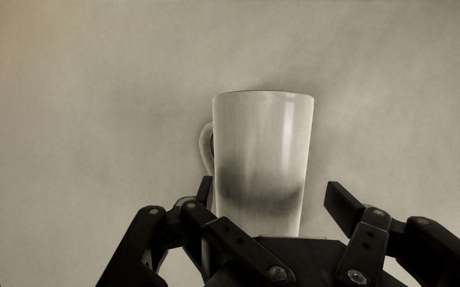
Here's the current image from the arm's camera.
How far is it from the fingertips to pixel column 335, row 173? 77 mm
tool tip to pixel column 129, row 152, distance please 194 mm
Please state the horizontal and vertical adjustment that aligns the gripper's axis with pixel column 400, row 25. right by 123 mm / up by 129 mm
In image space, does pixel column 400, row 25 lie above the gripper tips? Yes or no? yes
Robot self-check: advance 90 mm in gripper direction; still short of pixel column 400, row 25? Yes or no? no
